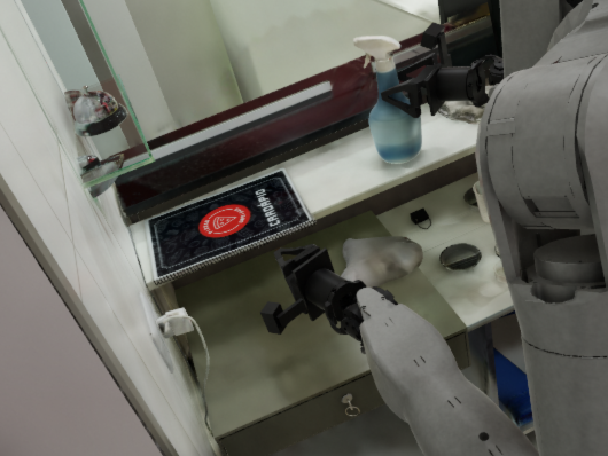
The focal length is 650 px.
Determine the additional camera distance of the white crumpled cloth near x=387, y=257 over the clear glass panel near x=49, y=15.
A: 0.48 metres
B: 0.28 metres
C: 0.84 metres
A
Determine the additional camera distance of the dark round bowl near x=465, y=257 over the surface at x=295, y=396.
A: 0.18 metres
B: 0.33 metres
B
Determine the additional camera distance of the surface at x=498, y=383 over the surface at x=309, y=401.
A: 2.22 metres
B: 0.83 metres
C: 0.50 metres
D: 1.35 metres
C
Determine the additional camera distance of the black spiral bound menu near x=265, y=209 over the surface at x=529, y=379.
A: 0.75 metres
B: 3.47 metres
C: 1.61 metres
A
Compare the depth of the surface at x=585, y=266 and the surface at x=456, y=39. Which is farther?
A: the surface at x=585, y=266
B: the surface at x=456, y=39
B
